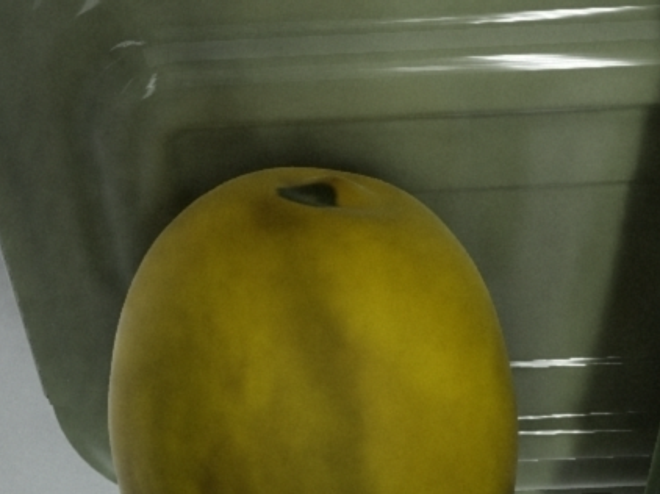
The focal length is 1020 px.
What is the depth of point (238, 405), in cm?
9.4
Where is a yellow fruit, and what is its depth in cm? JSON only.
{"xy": [332, 294], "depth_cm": 9.4}
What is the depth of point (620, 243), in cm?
13.2
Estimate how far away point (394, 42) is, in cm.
11.3
